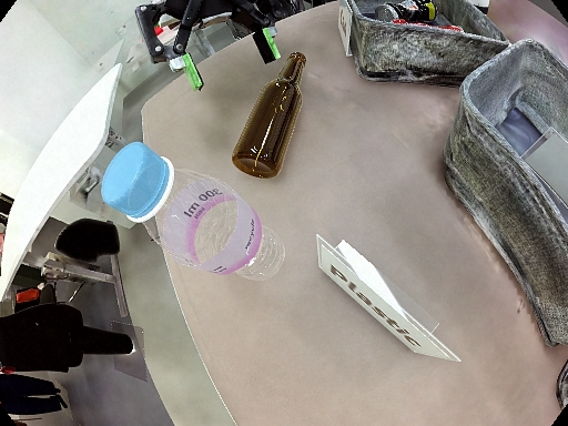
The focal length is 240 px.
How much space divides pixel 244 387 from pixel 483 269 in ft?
0.850

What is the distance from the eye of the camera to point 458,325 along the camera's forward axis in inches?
6.09

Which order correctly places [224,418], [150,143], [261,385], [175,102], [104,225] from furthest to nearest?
[104,225]
[224,418]
[175,102]
[150,143]
[261,385]

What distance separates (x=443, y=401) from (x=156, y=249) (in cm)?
155.5

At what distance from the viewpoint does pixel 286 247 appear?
227 mm

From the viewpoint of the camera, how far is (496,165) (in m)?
0.128

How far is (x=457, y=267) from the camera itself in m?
0.173

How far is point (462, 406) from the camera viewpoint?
12.1 cm

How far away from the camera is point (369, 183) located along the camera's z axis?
226 millimetres

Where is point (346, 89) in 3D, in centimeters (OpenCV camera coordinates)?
(8.4, -16.6, 27.9)

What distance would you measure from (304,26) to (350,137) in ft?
1.057

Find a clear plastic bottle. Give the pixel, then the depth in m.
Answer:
[232,242], 0.121 m

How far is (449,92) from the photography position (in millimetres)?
236

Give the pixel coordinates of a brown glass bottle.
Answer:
(277,122)

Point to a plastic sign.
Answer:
[376,292]

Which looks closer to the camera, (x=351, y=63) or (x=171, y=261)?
(x=171, y=261)

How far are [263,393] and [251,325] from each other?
2.82 inches

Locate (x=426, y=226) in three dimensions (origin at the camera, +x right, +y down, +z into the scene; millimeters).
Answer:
(135, 13, 195)

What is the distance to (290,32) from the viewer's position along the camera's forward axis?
14.77 inches

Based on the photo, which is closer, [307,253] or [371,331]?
[371,331]
